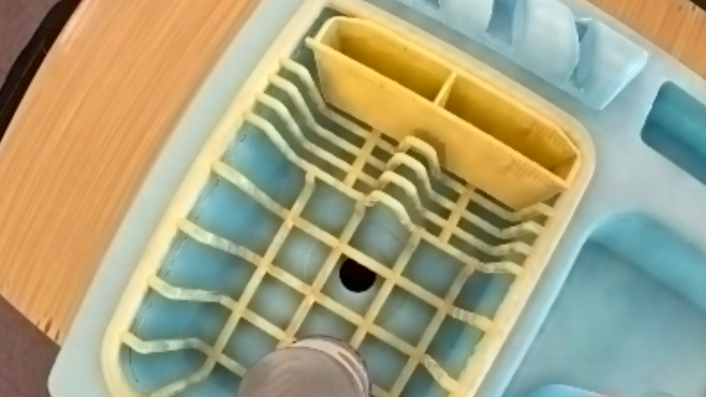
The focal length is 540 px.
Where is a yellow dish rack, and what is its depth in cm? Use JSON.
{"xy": [500, 128], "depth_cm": 21.5}
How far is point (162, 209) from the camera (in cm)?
19.8
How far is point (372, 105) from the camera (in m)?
0.216
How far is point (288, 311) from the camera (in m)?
0.248
